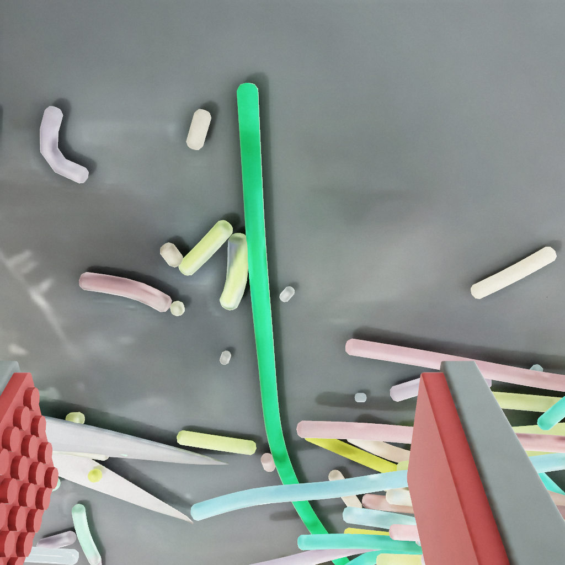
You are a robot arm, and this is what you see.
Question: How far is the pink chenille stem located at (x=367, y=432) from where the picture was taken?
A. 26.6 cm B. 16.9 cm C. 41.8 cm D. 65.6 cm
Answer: A

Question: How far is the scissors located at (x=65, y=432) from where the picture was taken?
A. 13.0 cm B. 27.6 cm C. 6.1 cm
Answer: B

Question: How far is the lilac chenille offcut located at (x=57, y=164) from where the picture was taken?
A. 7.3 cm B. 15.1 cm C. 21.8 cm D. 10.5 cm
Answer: C

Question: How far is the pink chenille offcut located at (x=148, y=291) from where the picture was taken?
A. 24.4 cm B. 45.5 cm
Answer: A

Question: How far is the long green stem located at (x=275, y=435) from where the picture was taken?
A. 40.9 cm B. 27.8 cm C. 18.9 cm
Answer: B

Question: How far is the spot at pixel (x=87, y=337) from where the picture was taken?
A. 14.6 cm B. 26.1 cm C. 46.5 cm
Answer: B

